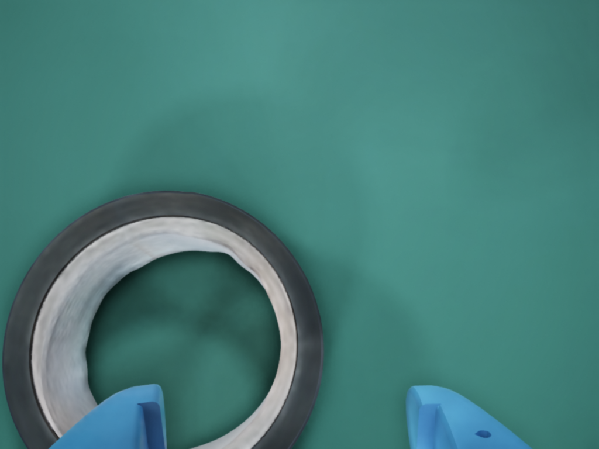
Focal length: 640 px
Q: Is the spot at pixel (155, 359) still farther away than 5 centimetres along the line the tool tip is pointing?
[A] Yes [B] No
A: [B] No
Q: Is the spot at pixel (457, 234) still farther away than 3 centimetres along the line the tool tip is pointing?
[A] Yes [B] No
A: [A] Yes
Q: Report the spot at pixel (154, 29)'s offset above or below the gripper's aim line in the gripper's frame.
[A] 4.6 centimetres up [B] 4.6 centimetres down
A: [A] 4.6 centimetres up
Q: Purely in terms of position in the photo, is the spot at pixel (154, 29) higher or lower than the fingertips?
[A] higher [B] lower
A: [A] higher
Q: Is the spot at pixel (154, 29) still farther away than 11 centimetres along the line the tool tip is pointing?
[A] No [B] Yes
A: [A] No
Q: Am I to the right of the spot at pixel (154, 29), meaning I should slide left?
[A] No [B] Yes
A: [B] Yes
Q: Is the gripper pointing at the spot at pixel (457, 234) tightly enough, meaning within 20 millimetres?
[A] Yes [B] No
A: [B] No
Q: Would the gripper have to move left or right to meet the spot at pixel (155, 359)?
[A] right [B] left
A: [B] left
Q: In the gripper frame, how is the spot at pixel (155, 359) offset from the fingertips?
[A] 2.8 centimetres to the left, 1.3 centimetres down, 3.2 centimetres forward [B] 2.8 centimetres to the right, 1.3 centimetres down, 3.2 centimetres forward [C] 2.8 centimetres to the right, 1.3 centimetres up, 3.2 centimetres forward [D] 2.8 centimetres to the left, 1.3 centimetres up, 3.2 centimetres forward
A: [A] 2.8 centimetres to the left, 1.3 centimetres down, 3.2 centimetres forward
